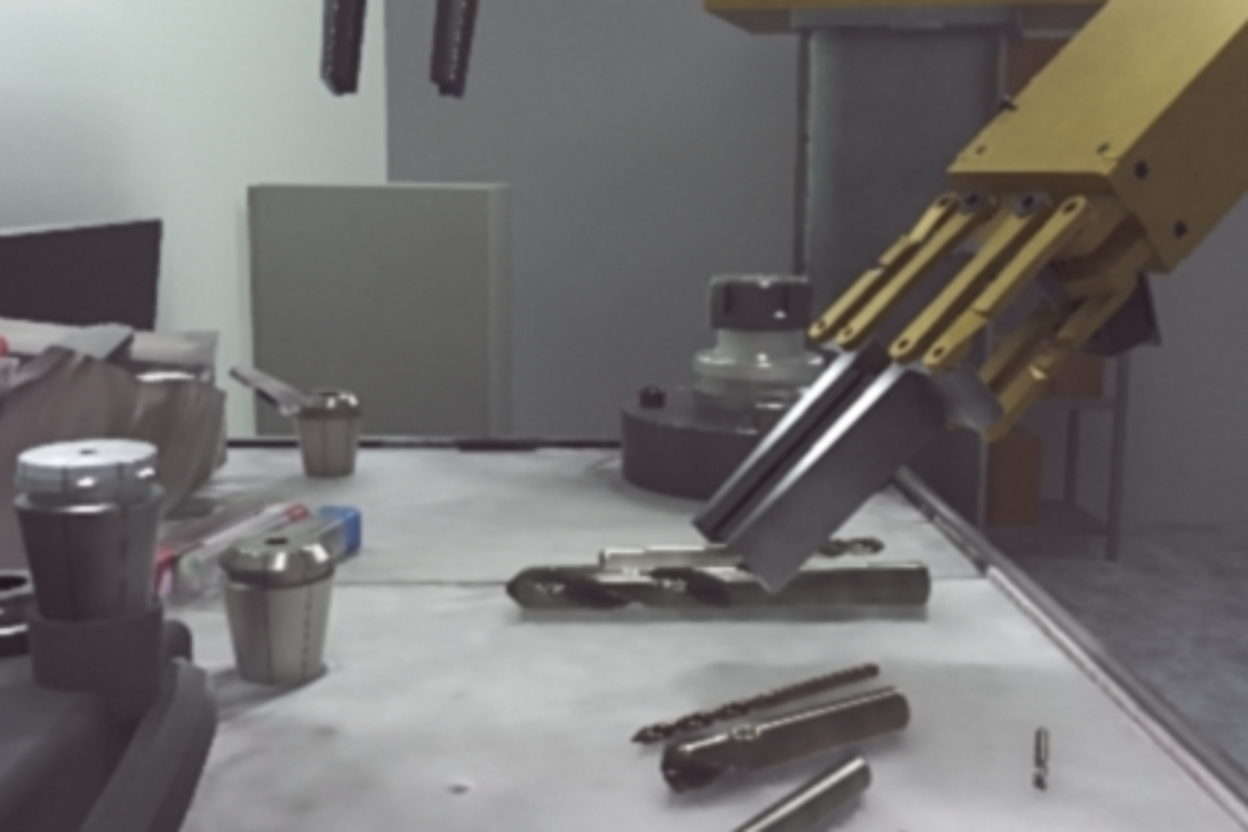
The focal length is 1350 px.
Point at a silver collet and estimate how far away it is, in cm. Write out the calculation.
Location: (280, 624)
Endpoints: (276, 533), (276, 685)
Apparent size = 685 - 533 = 152 px
True size: about 4.2 cm
Distance from the camera = focal length * true size / apparent size = 1350 * 4.2 / 152 = 37.3 cm
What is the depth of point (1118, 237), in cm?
39.8
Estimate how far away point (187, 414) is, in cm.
50.9
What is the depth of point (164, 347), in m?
0.630
